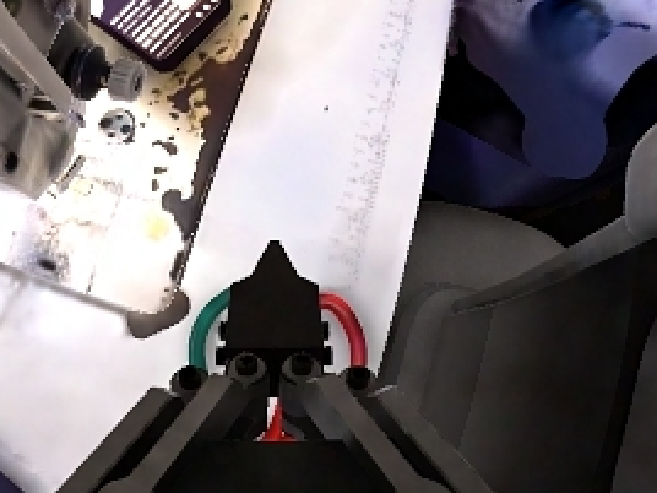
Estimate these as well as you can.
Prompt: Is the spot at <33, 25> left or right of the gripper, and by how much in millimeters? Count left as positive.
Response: 90

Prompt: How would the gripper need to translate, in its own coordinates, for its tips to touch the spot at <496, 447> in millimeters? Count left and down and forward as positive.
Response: -155, 208, 38

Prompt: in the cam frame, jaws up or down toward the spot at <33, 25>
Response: up

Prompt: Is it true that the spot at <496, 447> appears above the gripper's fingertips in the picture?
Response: no

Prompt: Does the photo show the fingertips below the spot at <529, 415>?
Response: no

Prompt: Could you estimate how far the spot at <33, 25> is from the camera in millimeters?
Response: 177

